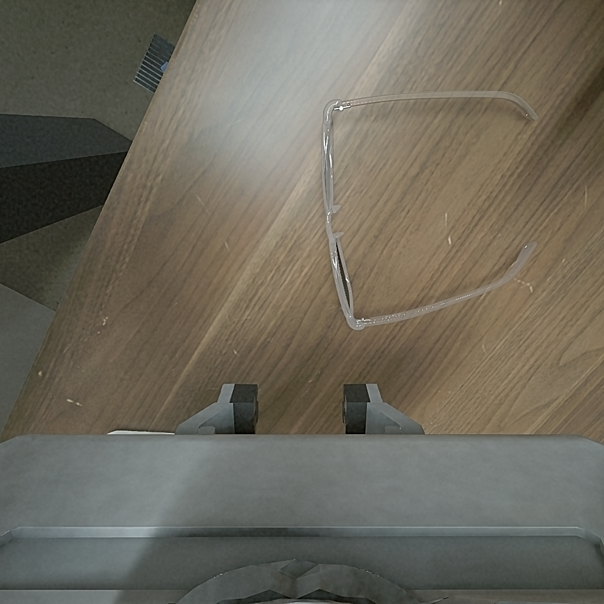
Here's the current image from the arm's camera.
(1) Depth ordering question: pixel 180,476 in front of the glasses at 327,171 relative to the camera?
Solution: Yes
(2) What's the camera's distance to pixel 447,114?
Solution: Roughly 288 millimetres
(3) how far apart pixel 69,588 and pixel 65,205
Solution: Roughly 884 millimetres
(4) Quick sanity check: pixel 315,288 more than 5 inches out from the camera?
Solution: Yes
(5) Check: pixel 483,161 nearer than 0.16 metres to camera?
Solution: No
